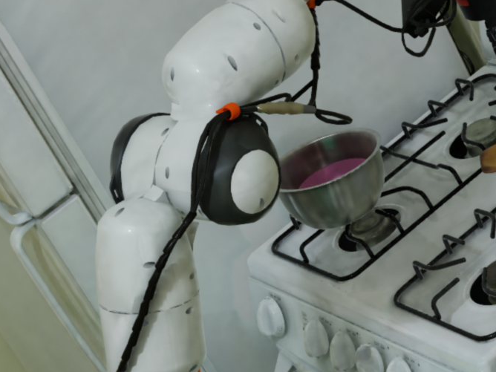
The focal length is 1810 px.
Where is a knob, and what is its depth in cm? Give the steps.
Location: (312, 338)
Opposite edges: (310, 320), (319, 355)
Size in the image = sqrt((319 - 310)^2 + (355 - 320)^2) = 36 px
True size ≈ 5.1 cm
Distance = focal length * true size / size in the image = 1810 * 5.1 / 36 = 256.4 cm
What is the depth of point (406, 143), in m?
2.80
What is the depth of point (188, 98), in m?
1.95
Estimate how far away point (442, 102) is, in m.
2.84
